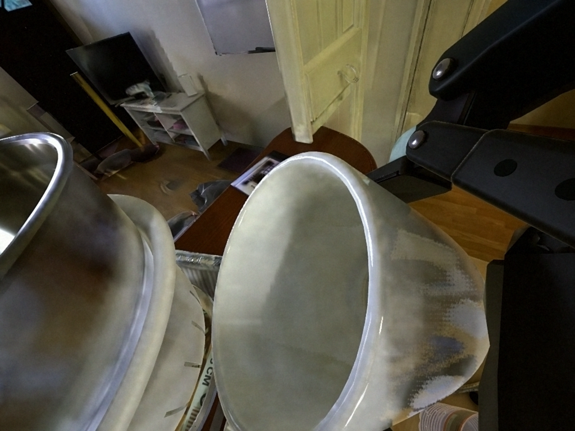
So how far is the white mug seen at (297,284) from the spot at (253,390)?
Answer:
56 millimeters
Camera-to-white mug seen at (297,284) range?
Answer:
119 millimeters
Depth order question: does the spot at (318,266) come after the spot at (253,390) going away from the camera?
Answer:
yes
